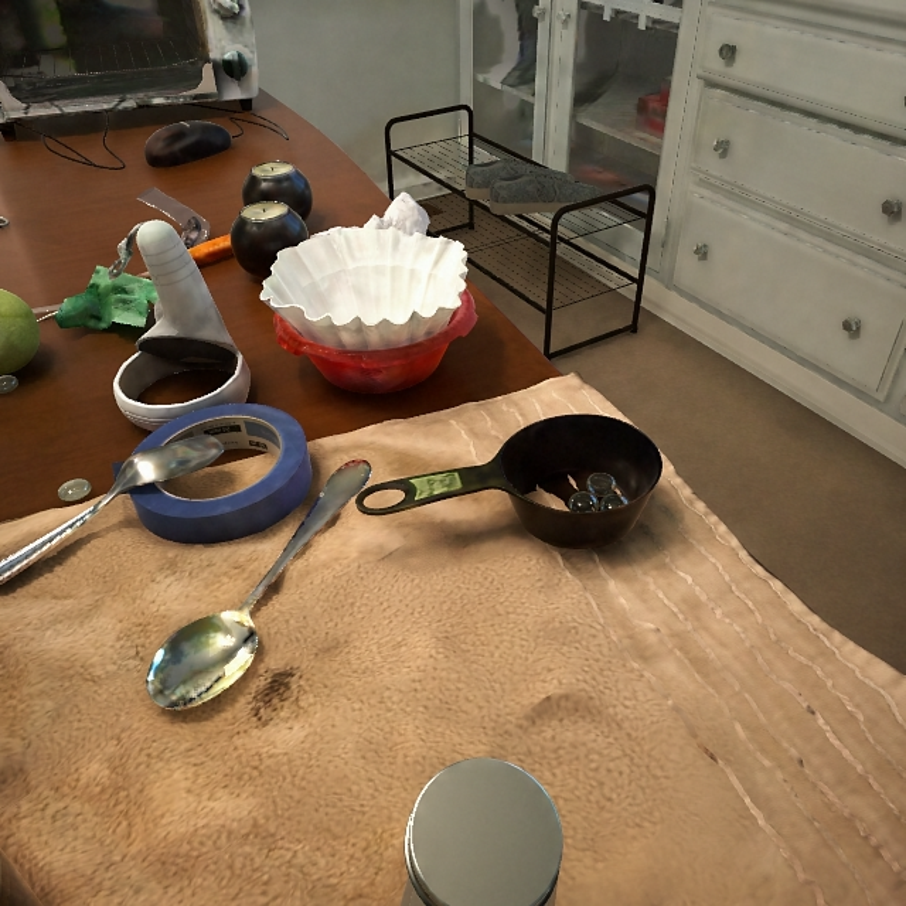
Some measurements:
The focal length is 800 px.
Looking at the computer mouse at (176, 140) and the black measuring cup at (549, 467), the one further back is the computer mouse.
The physical length of the computer mouse at (176, 140) comes to roughly 10.7 cm.
The computer mouse at (176, 140) is roughly 5.3 cm across.
